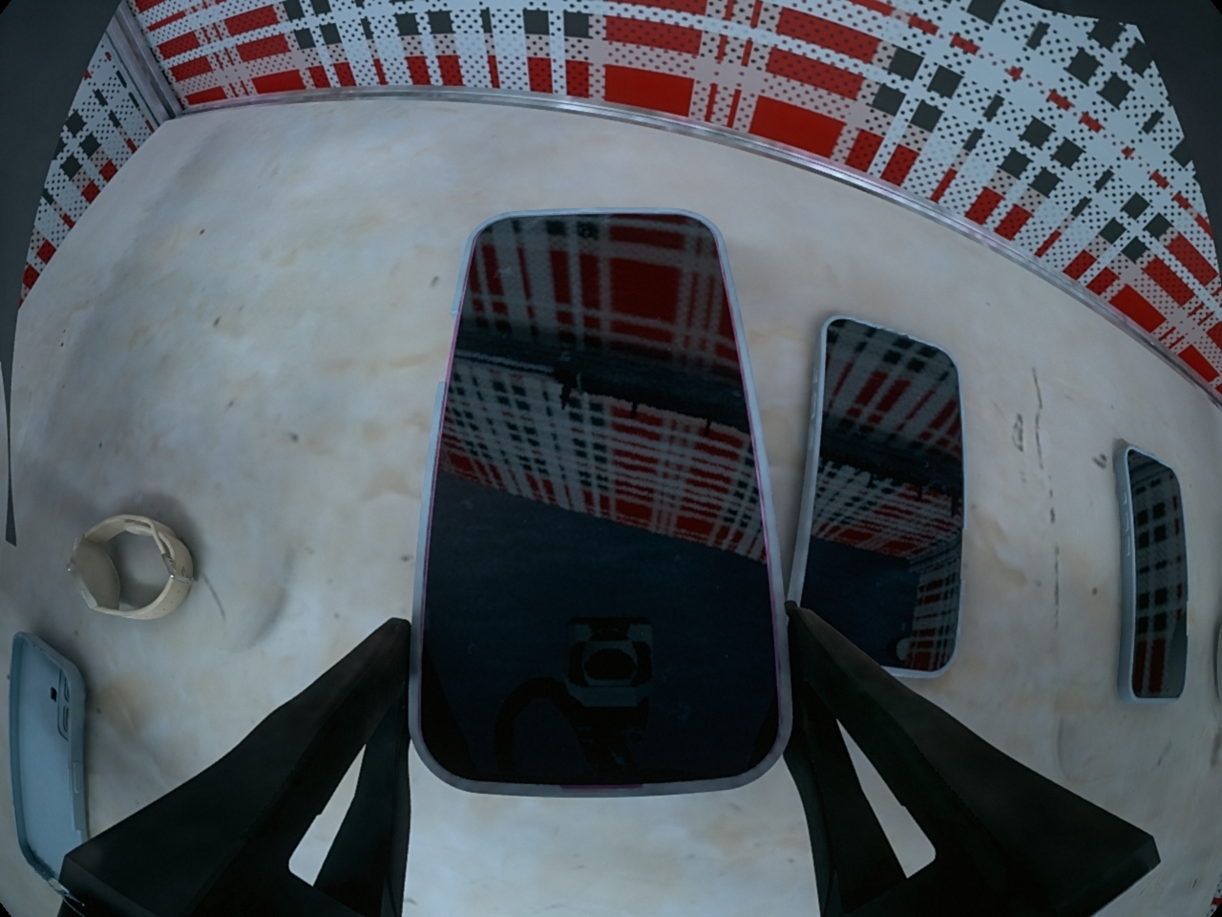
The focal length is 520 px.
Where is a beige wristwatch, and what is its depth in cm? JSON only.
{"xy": [99, 579], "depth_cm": 14.8}
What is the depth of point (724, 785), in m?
0.082
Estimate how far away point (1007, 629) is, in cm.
17.5
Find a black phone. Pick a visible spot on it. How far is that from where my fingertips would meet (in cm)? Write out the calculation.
Where the fingertips would meet: pixel (599, 655), depth ≈ 9.9 cm
Black phone: pixel (638, 561), depth ≈ 10.1 cm
Ahead = object depth − fingertip depth = 10.1 − 9.9 = 0.2 cm
Right of the fingertips ≈ 0.8 cm
Down from the fingertips ≈ -1.9 cm
Straight-line distance = √(ahead² + right² + down²) = √(0.2² + 0.8² + (-1.9)²) = 2.1 cm
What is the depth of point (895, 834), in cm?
14.6
